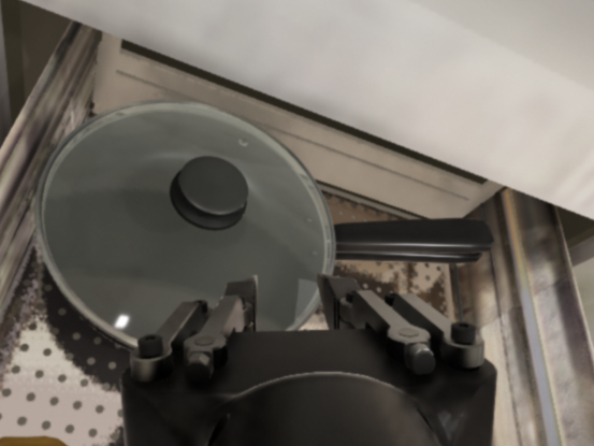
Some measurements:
| camera depth of the frying pan located at (x=447, y=257) (centimeters) | 44.4 |
| distance from camera to the point at (x=319, y=405) (centimeters) | 8.2 |
| the point at (x=538, y=383) distance to camera (centimeters) | 39.5 |
| the point at (x=539, y=305) rearward offset from the point at (x=18, y=139) (centimeters) | 15.2 |
